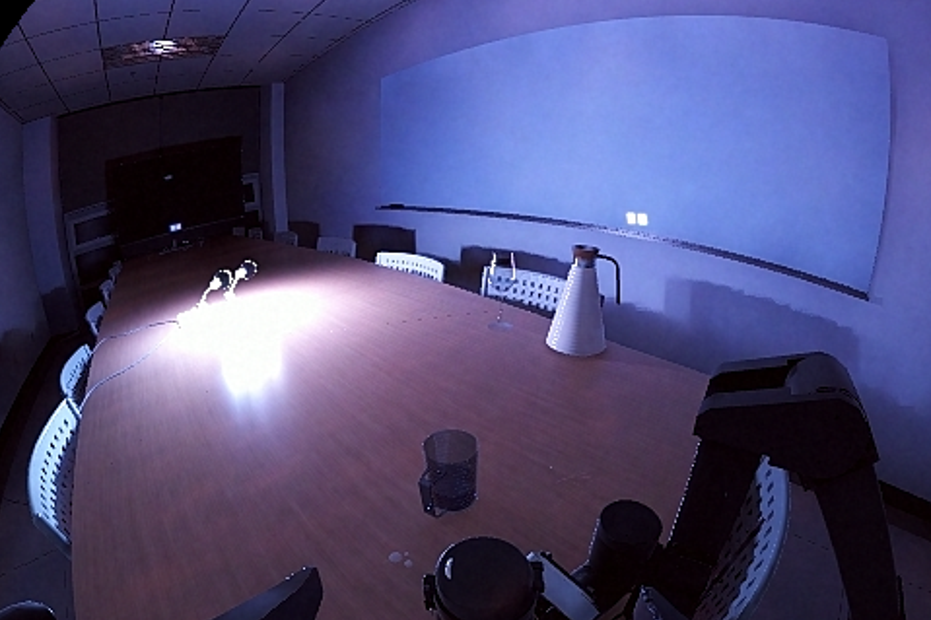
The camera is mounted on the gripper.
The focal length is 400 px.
(1) Would the black insulated cup at <488, 589> remain out ahead of the end effector after it moves 4.4 centimeters forward? Write 1 for yes and 0 for no.
Solution: 1
(2) Relative move from jaws to the spot at <418, 615>? Measure in centimetres.
Solution: 8.8 centimeters to the left, then 27.8 centimeters down, then 24.0 centimeters forward.
(3) Check whether the clear cup at <453, 488> sits less than 60 centimeters away from the jaw tips. Write 1 for yes and 0 for no.
Solution: 1
